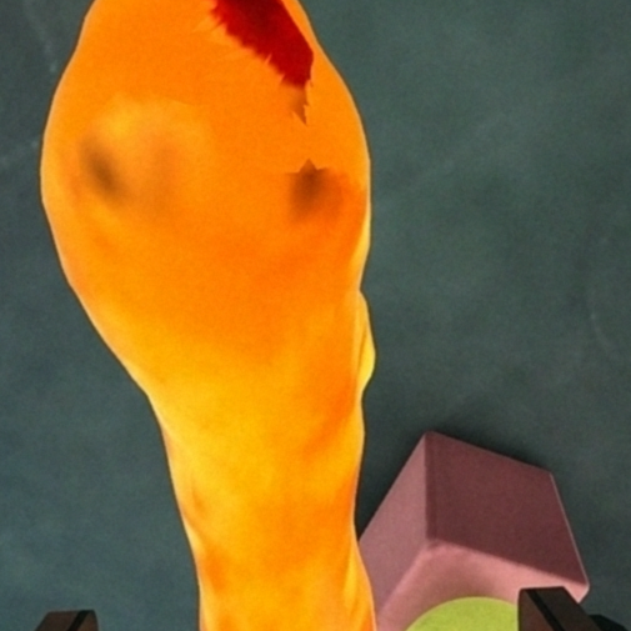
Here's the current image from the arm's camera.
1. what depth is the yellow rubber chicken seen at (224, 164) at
8.1 cm
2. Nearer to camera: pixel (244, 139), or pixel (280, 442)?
pixel (244, 139)
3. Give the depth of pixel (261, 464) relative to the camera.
10.5 cm
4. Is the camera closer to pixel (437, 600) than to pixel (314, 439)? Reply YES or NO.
NO
